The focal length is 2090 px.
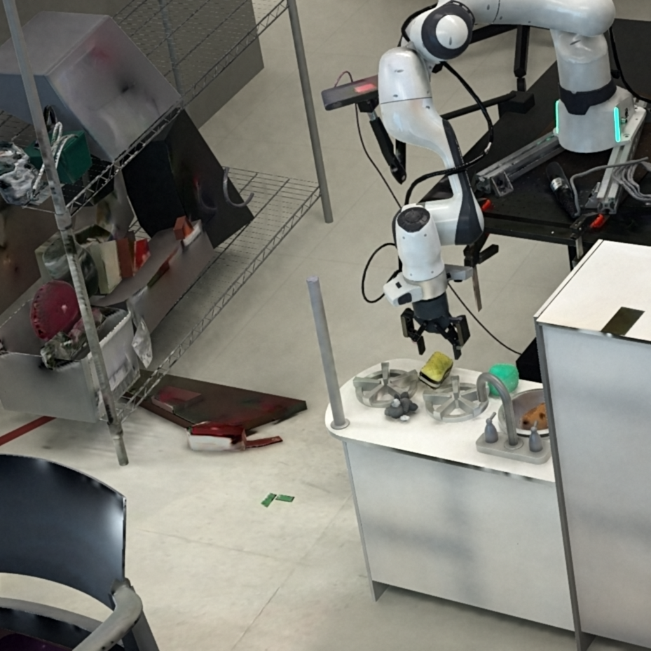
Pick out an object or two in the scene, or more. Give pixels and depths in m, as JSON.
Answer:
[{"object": "tap spout", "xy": [484, 380], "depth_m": 4.130}, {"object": "dark angular panel", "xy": [175, 400], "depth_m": 5.258}, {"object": "small grey plushie", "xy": [401, 404], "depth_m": 4.330}]

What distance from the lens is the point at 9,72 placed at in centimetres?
488.6

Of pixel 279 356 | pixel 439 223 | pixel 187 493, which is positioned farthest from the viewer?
pixel 279 356

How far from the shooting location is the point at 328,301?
5647 mm

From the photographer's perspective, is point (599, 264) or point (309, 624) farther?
point (309, 624)

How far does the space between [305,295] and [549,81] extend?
1.059 metres

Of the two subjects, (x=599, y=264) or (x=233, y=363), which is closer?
(x=599, y=264)

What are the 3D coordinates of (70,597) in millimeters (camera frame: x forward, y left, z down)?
(4725, 577, 616)

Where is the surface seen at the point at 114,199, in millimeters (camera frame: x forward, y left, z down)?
(5560, 562, -336)

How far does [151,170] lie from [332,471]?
1000 millimetres

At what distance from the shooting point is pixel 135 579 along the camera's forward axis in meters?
4.745

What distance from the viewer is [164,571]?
4.752m

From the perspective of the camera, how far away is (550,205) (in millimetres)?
4452

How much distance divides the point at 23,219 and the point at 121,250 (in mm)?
656

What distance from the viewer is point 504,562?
426.9cm

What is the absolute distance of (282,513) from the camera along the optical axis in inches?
191.69

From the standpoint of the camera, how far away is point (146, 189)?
18.076 feet

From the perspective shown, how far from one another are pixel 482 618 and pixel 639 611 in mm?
417
